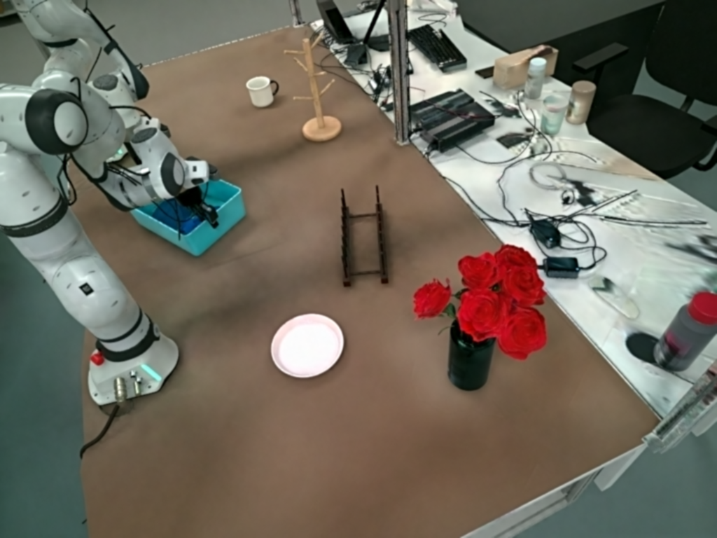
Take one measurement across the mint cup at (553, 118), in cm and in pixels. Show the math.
Physical size ~ 13.1 cm
Opposite edges: (551, 135), (557, 95)
Size in the image = sqrt((557 - 551)**2 + (135 - 95)**2) = 40 px
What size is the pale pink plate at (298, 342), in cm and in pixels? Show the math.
Physical size ~ 18.3 cm
Opposite edges: (274, 362), (340, 329)
Size in the image = sqrt((340 - 274)**2 + (362 - 329)**2) = 74 px
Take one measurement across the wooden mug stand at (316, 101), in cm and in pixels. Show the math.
Physical size ~ 35.2 cm
Opposite edges: (304, 39), (324, 140)
Size in the image = sqrt((324 - 304)**2 + (140 - 39)**2) = 103 px
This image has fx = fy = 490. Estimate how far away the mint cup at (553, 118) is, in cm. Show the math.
Depth = focal length * physical size / size in the image = 490 * 13.1 / 40 = 160.5 cm
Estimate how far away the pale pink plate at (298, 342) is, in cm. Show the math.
Depth = focal length * physical size / size in the image = 490 * 18.3 / 74 = 121.2 cm
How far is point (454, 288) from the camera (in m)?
1.34
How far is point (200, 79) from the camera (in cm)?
224.8
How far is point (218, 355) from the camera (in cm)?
127.8
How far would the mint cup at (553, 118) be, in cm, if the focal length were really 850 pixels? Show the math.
Depth = focal length * physical size / size in the image = 850 * 13.1 / 40 = 278.4 cm
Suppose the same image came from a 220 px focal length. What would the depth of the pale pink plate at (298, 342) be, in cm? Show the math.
Depth = focal length * physical size / size in the image = 220 * 18.3 / 74 = 54.4 cm
